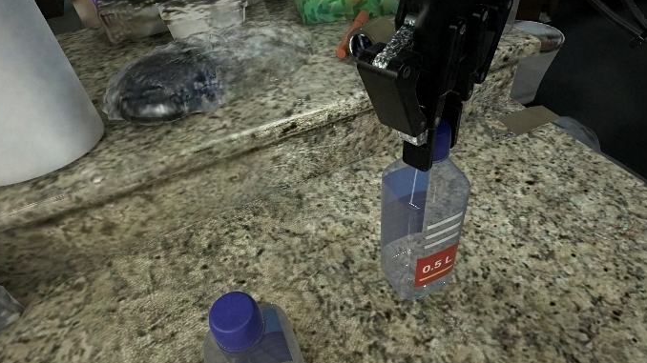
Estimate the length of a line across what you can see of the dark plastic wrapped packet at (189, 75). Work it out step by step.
True size ≈ 30.5 cm
Opposite edges: (101, 107), (311, 33)
Size in the image = √((311 - 101)² + (107 - 33)²) = 223 px
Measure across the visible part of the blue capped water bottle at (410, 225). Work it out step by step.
True size ≈ 7.1 cm
Opposite edges: (380, 225), (462, 226)
Size in the image = √((462 - 380)² + (226 - 225)²) = 82 px
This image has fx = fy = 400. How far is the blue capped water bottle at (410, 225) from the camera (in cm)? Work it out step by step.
Distance = focal length × true size / size in the image = 400 × 7.1 / 82 = 34.6 cm
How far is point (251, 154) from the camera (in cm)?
50.4
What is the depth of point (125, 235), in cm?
49.5
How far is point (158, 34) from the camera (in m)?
0.698
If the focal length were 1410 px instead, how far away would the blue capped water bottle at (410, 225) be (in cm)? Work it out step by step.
Distance = focal length × true size / size in the image = 1410 × 7.1 / 82 = 122.1 cm
